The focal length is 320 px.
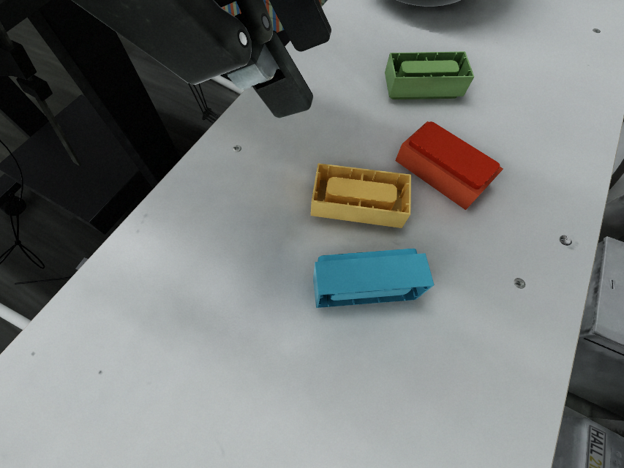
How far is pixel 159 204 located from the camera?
0.234 meters

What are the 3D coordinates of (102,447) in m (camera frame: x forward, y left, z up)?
(0.167, 0.113, -0.115)

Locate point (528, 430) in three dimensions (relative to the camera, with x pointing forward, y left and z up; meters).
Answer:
(0.180, -0.116, -0.105)

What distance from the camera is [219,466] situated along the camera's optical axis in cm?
16.6

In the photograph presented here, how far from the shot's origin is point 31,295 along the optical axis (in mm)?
1027

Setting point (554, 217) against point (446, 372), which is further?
point (554, 217)

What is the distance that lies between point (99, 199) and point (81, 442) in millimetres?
1003

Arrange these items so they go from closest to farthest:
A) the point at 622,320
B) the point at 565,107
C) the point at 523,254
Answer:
the point at 523,254 → the point at 565,107 → the point at 622,320

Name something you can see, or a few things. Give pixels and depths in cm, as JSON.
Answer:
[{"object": "blue toy block", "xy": [345, 278], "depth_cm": 18.0}, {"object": "green toy block", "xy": [417, 80], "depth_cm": 26.8}, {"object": "red toy block", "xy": [429, 158], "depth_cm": 23.5}, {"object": "yellow toy brick", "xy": [347, 202], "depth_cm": 22.1}]

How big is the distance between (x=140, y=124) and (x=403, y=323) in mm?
668

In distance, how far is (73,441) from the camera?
167 millimetres

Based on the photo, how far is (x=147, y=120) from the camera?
2.160ft

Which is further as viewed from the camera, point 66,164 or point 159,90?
point 159,90

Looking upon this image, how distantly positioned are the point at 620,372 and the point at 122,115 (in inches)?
45.23

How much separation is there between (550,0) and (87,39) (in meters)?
0.617

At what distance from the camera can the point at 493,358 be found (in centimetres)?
19.6

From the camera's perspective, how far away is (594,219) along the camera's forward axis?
240mm

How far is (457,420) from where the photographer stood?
0.593 ft
